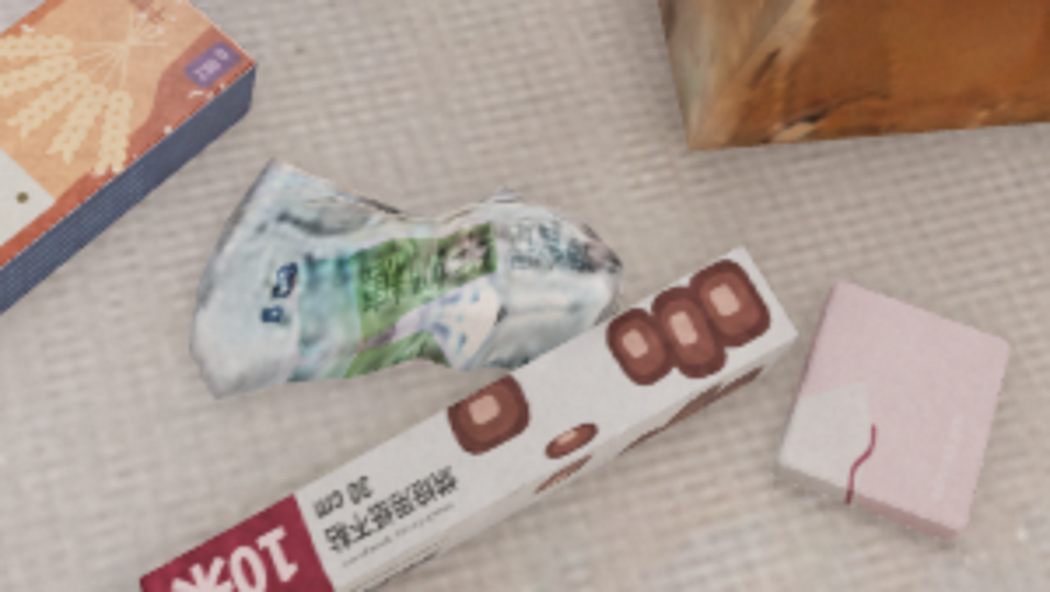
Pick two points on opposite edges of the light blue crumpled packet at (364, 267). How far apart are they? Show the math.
True span ~ 18.5 cm
Opposite edges: (199, 283), (605, 244)
Span in the image = sqrt((605 - 199)**2 + (283 - 244)**2) = 408 px
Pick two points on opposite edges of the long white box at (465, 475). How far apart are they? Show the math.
True span ~ 5.4 cm
Opposite edges: (433, 417), (493, 525)
Span in the image = sqrt((493 - 433)**2 + (525 - 417)**2) = 124 px
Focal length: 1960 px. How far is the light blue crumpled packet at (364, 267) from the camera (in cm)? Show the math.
Distance = focal length * true span / span in the image = 1960 * 18.5 / 408 = 88.9 cm
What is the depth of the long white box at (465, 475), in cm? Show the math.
Distance = focal length * true span / span in the image = 1960 * 5.4 / 124 = 85.4 cm
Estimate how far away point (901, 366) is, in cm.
91.6
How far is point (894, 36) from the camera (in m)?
0.92
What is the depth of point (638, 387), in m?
0.87
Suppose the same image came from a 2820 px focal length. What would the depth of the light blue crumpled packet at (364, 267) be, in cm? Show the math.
Distance = focal length * true span / span in the image = 2820 * 18.5 / 408 = 127.9 cm
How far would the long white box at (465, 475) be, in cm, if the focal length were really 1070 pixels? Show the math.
Distance = focal length * true span / span in the image = 1070 * 5.4 / 124 = 46.6 cm
